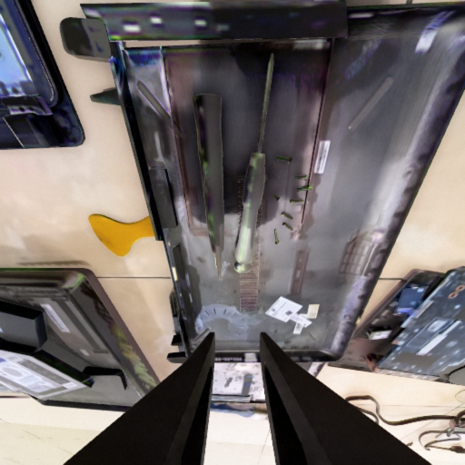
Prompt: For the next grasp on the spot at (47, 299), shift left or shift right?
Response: Left.

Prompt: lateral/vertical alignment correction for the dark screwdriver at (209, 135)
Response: 1.8 cm left; 12.1 cm up.

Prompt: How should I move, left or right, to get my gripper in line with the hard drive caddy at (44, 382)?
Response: Left.

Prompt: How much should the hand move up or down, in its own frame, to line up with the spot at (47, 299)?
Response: 3.1 cm down.

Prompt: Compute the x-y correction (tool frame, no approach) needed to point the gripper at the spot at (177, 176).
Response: 4.8 cm left; 9.9 cm up.

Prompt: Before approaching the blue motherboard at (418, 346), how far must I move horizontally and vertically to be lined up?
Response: 25.2 cm right; 11.9 cm down.

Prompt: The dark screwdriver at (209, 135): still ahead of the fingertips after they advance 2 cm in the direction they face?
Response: Yes.

